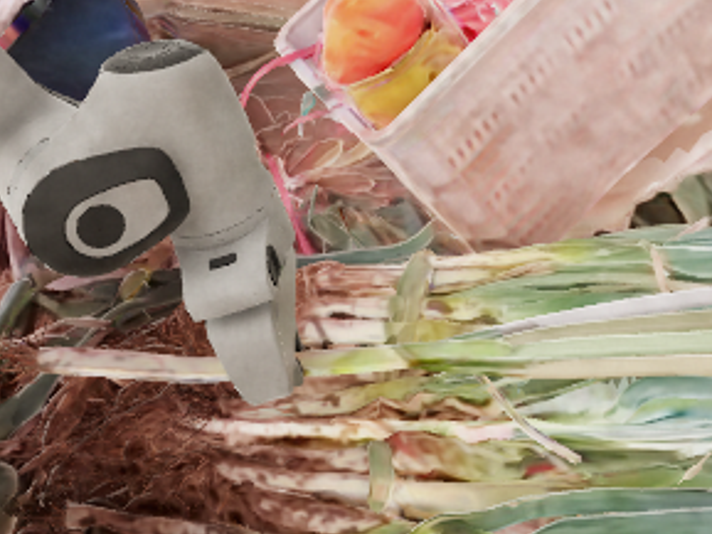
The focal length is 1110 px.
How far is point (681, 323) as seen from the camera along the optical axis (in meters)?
0.94

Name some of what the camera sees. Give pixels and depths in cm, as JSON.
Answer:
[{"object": "green onion", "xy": [577, 345], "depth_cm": 92.6}, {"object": "white plastic basket", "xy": [511, 94], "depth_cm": 119.0}]

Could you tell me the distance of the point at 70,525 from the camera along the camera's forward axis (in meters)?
0.94

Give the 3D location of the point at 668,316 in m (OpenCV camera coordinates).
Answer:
(0.269, 0.042, 0.946)

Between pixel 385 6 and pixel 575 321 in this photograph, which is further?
pixel 385 6

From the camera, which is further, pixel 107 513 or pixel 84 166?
pixel 107 513

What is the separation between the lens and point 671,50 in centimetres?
123.7

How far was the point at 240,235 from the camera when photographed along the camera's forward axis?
81.4cm

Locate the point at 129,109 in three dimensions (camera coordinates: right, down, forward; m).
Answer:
(-0.152, -0.106, 0.756)

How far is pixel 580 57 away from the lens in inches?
47.22

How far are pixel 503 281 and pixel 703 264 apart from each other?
0.20 metres

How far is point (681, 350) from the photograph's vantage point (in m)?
0.92

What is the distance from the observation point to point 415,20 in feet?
3.97

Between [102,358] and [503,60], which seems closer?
[102,358]

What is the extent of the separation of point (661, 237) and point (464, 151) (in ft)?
0.76

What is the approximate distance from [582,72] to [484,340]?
415 millimetres

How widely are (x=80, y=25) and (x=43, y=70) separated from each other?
100 mm

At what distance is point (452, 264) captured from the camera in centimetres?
117.9
